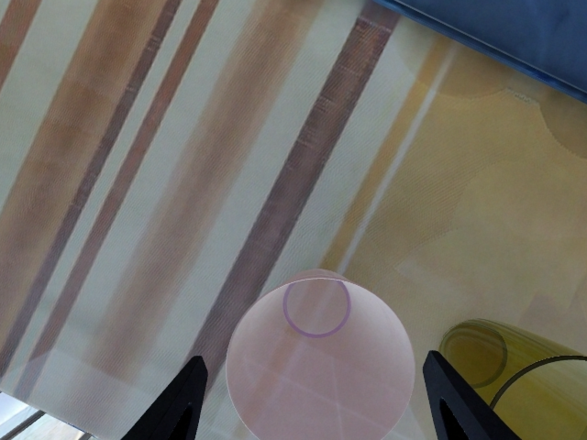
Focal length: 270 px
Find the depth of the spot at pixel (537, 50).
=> Its depth is about 160 millimeters.
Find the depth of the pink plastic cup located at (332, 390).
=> Its depth is about 137 millimeters.
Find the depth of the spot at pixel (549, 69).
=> Its depth is about 160 millimeters.
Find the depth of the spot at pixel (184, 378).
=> Its depth is about 97 millimeters.
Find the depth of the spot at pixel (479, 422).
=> Its depth is about 71 millimeters.
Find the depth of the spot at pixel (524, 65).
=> Its depth is about 150 millimeters.
